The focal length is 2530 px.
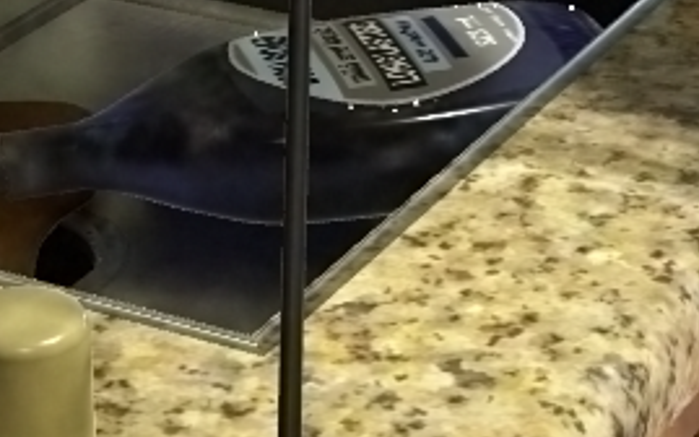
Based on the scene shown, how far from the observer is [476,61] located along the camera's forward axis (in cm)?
105.8

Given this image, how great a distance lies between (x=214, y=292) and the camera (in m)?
1.004

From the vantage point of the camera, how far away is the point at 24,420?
1.798 feet

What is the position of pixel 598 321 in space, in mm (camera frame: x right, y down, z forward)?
(64, 26, 650)

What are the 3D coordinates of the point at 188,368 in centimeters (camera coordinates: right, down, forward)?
(-4.0, 3.7, 62.8)

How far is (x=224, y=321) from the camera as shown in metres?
0.981

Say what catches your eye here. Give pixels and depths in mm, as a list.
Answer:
- beige cylinder [19,383]: 544 mm

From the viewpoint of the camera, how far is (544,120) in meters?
0.763

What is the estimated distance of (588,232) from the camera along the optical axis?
69.6 centimetres

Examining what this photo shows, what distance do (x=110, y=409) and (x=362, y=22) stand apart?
0.508 meters

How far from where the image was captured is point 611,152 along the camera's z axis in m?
0.743

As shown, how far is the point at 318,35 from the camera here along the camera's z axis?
1.083 meters
